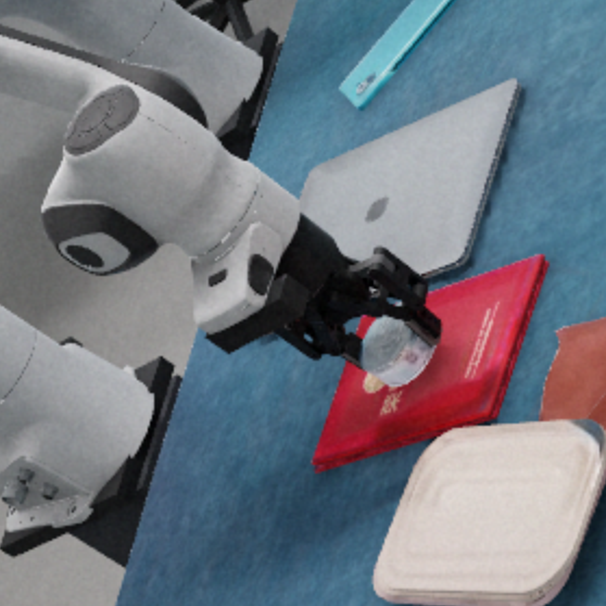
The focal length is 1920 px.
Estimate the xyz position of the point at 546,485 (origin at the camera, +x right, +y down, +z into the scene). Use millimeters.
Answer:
(170, 128, 1346)

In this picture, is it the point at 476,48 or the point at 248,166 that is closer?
the point at 248,166

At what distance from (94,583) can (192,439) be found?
1.679 metres

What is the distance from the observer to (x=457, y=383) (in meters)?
1.554

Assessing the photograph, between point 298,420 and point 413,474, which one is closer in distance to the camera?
point 413,474

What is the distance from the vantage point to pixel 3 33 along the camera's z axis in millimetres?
1558

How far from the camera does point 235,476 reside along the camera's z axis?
1.770 metres

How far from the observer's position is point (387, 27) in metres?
2.077

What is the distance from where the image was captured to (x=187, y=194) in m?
1.457

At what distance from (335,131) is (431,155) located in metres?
0.247

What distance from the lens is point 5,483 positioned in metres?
1.978

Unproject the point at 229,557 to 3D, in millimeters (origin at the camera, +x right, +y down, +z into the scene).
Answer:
(-64, 222, 1698)

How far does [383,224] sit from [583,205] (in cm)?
26.4

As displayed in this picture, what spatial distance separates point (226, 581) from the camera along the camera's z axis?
1.678 meters

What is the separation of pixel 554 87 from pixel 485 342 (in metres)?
0.294

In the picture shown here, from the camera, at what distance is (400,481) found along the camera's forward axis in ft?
5.113
